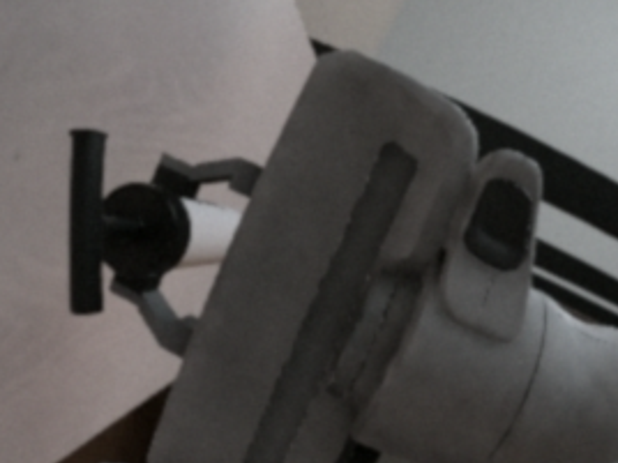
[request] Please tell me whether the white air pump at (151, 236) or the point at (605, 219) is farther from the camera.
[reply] The point at (605, 219).
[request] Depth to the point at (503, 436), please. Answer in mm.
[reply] 167 millimeters.
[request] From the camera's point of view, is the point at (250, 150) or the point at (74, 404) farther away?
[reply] The point at (250, 150).
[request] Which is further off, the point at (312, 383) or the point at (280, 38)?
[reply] The point at (280, 38).
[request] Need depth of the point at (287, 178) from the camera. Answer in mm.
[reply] 202 millimeters.
